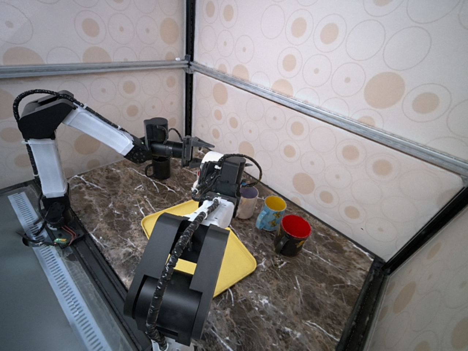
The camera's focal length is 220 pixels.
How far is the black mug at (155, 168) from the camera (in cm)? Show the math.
Actual span ≈ 10.9 cm
Edges: (145, 168), (170, 168)
Span in pixels = 170 - 145 = 25 px
Distance = focal length * actual span / span in pixels = 220 * 10.9 / 25 = 95.9 cm
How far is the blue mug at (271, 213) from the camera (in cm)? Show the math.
Actual span ≈ 13.7 cm
Edges: (265, 229), (278, 196)
Span in pixels = sqrt((278 - 265)^2 + (229 - 196)^2) = 35 px
Distance = focal length * actual span / span in pixels = 220 * 13.7 / 35 = 86.1 cm
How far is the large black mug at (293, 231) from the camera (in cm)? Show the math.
Actual span ≈ 15.0 cm
Edges: (283, 255), (300, 216)
Span in pixels = sqrt((300 - 283)^2 + (255 - 216)^2) = 43 px
Distance = focal length * actual span / span in pixels = 220 * 15.0 / 43 = 76.7 cm
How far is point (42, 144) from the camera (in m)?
0.57
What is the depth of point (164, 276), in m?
0.21
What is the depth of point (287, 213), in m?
0.97
